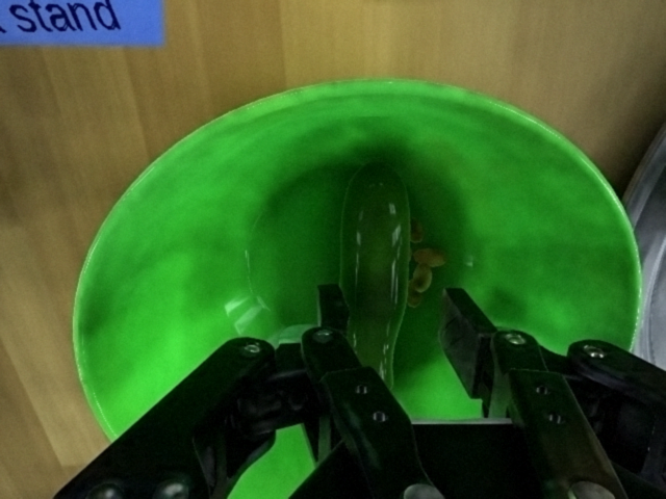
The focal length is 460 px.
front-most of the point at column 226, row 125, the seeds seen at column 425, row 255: The point at column 226, row 125
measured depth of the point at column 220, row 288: 17.9 cm
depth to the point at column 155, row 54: 15.3 cm
